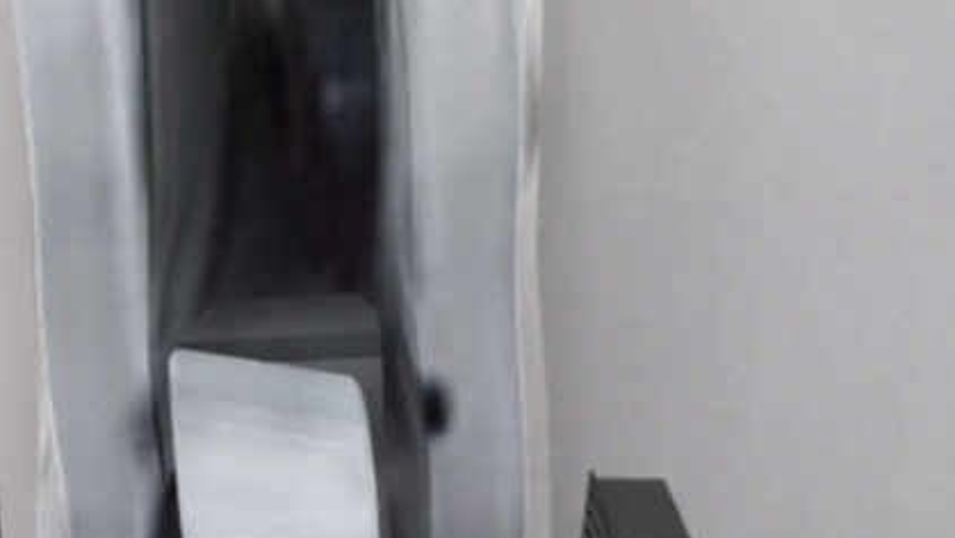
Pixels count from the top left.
Estimate how far the surface at (586, 302) sits to the left or right of the gripper tips. Round it.
right 2 inches
Which way, and how far, should the hand shift sideways to be centered on the surface at (789, 354)? Round it.
right 3 inches
With 3.7 inches more along my pointing direction, would I still be short of the surface at (789, 354)?
nope
